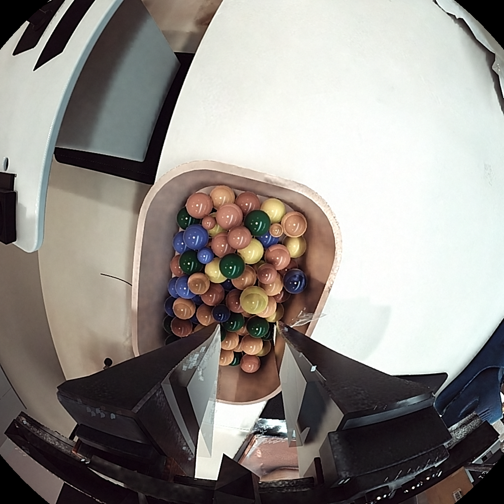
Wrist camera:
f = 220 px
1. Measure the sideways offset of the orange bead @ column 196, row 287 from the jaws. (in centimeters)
About 3.3 cm to the left.
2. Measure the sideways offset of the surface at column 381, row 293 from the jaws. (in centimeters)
About 12.2 cm to the right.
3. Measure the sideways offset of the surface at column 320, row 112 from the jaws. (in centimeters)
About 5.5 cm to the right.
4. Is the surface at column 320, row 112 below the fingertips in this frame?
No.
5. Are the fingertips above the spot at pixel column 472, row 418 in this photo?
Yes.
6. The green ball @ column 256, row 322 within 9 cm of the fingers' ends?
yes
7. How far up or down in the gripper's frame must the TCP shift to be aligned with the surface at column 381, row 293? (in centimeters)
In the end effector's frame, the vertical correction needed to align with the surface at column 381, row 293 is 1.6 cm down.
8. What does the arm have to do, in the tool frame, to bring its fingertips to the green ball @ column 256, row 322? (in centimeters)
The fingertips will meet the green ball @ column 256, row 322 after a gripper-frame move of 0.5 cm to the right, 2.2 cm down and 3.7 cm forward.
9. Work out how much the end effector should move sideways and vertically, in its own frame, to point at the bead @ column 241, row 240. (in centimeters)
It's 0.4 cm to the left and 4.1 cm up.
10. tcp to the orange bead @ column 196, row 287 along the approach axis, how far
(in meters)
Estimated 0.027 m.
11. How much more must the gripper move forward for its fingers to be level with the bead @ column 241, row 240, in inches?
1.1 in.
